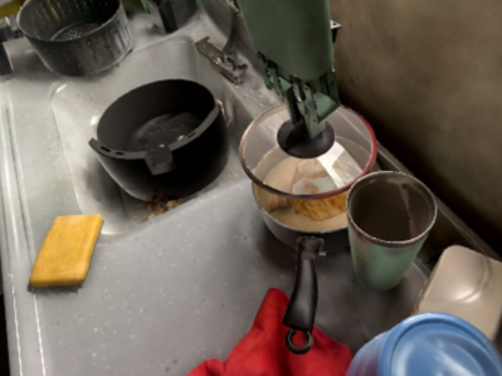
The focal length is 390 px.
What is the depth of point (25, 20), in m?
0.845
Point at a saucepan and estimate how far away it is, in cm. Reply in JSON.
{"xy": [315, 233], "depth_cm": 47.0}
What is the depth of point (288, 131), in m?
0.476
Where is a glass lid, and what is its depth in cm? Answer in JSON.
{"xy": [301, 164], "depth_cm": 45.6}
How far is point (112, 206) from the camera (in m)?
0.732
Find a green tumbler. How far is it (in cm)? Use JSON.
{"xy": [394, 200], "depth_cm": 44.5}
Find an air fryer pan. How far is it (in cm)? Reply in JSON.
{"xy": [174, 137], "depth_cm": 82.7}
